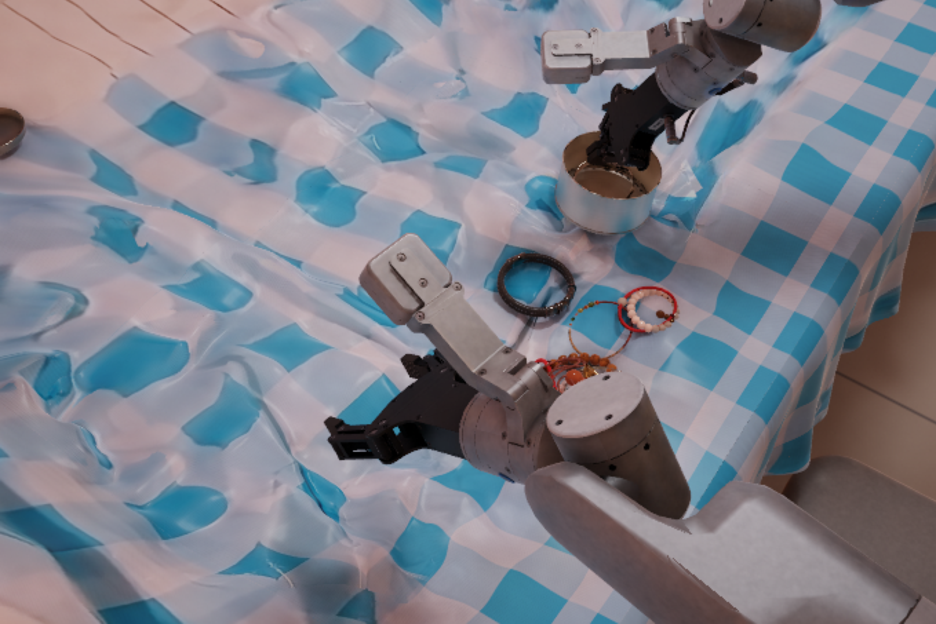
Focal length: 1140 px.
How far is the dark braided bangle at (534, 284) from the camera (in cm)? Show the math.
Real span ≈ 7.5 cm
Edges: (499, 273), (573, 297)
Span in the image = sqrt((573 - 499)^2 + (297 - 273)^2) = 78 px
Depth = focal length * real span / span in the image = 1140 * 7.5 / 78 = 109.6 cm
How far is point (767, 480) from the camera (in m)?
1.591
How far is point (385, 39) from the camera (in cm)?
133.7
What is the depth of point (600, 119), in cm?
126.0
